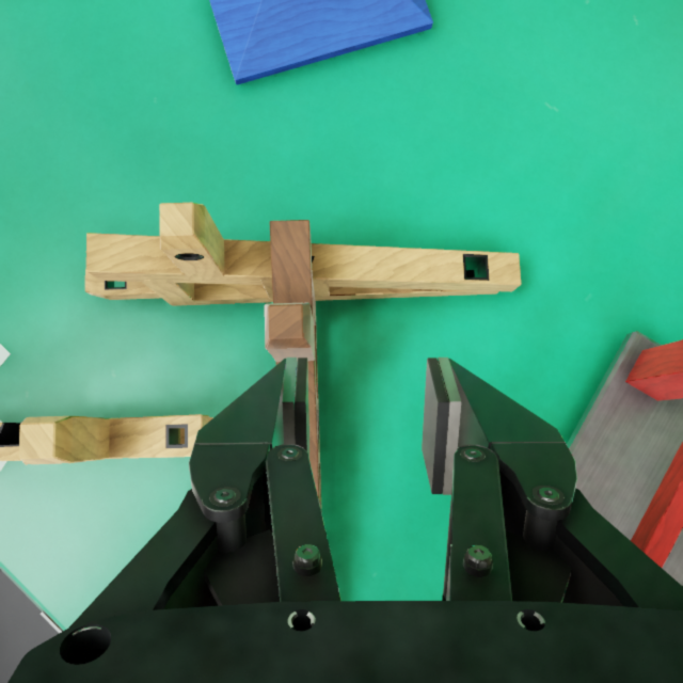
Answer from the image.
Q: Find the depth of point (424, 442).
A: ~6.9 in
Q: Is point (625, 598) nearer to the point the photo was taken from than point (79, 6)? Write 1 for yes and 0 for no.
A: 1
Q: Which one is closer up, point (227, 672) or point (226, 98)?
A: point (227, 672)
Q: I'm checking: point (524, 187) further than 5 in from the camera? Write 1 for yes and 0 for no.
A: 1
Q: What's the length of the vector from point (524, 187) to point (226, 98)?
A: ~5.6 in
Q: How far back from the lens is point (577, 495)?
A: ~4.5 in
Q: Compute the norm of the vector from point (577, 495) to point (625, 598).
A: ~0.8 in
